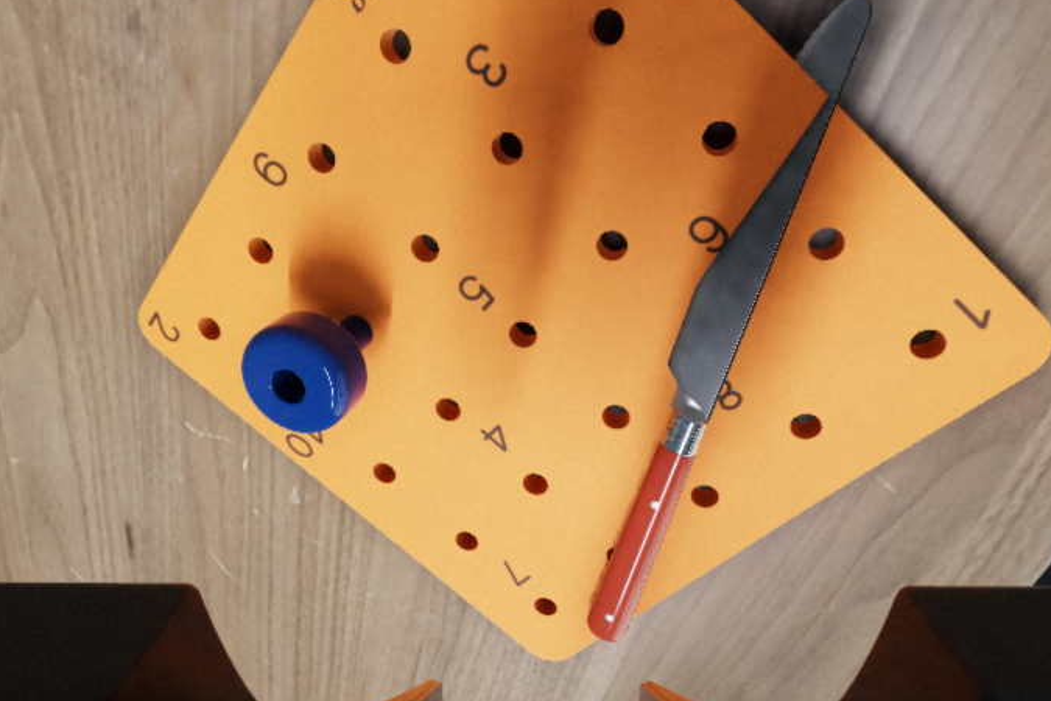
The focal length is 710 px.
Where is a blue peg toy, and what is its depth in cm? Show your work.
Pixel: (310, 357)
Endpoints: (241, 367), (367, 376)
Size in pixels = sqrt((367 - 241)**2 + (376 - 367)**2) = 126 px
Physical size ~ 3.5 cm
Distance from the camera = focal length * physical size / size in pixels = 710 * 3.5 / 126 = 19.7 cm
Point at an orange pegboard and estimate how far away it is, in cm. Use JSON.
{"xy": [544, 575], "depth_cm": 25.9}
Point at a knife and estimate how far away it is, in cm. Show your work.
Pixel: (639, 546)
Endpoints: (591, 633), (844, 0)
Size in pixels = sqrt((844 - 591)**2 + (633 - 0)**2) = 682 px
Physical size ~ 20.4 cm
Distance from the camera = focal length * physical size / size in pixels = 710 * 20.4 / 682 = 21.2 cm
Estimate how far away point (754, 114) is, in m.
0.176
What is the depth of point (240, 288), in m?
0.235
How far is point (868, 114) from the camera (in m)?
0.179
